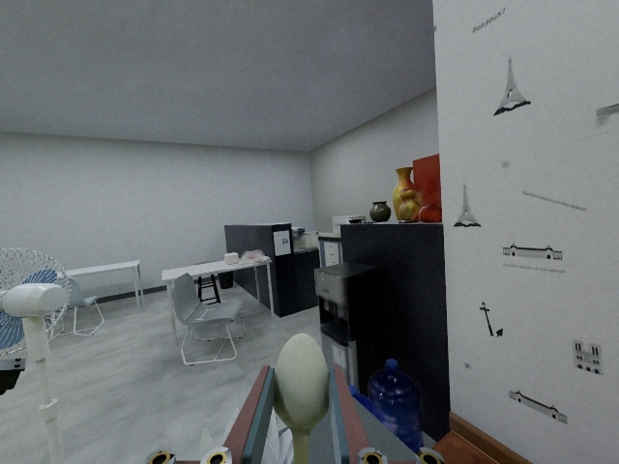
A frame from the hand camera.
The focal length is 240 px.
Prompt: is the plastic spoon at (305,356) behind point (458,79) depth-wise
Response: nope

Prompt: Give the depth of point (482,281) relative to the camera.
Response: 1045 millimetres.

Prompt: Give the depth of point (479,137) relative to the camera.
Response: 999 millimetres, roughly.

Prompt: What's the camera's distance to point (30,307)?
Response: Roughly 882 millimetres from the viewpoint.

